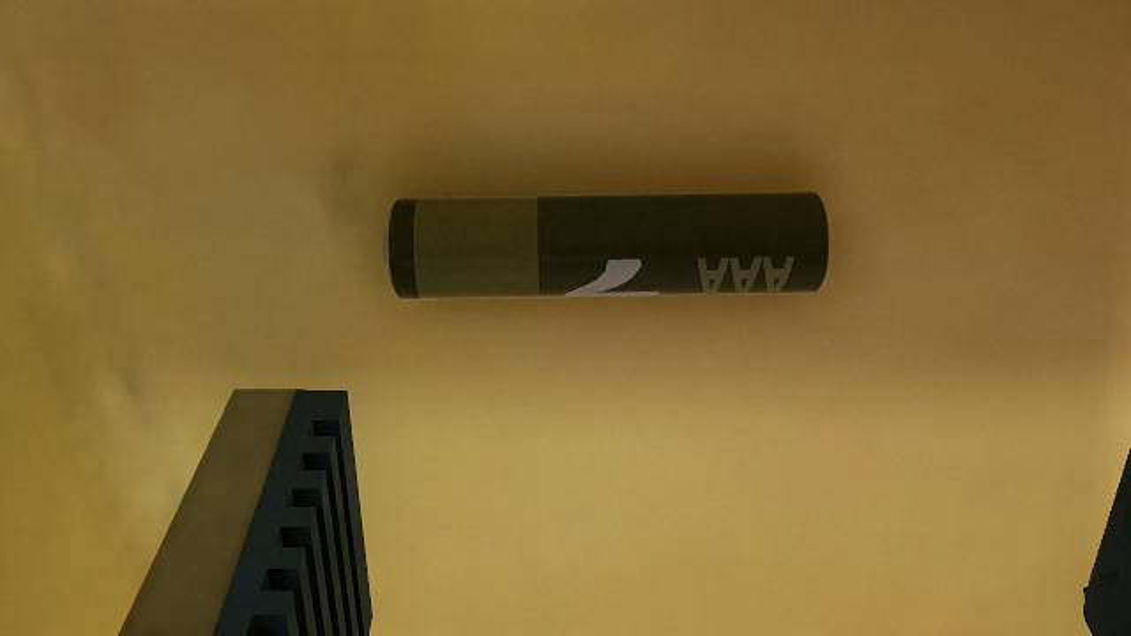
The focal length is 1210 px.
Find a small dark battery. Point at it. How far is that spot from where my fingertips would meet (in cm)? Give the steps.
Where the fingertips would meet: at (727, 512), depth ≈ 10.0 cm
Small dark battery: at (469, 248), depth ≈ 11.8 cm
Forward = object depth - fingertip depth = 11.8 - 10.0 = 1.8 cm
Right of the fingertips ≈ -2.3 cm
Down from the fingertips ≈ -2.3 cm
Total distance = sqrt(forward^2 + right^2 + down^2) = sqrt(1.8^2 + (-2.3)^2 + (-2.3)^2) = 3.7 cm
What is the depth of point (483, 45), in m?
0.117
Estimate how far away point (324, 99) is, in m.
0.120
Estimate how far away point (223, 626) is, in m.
0.072
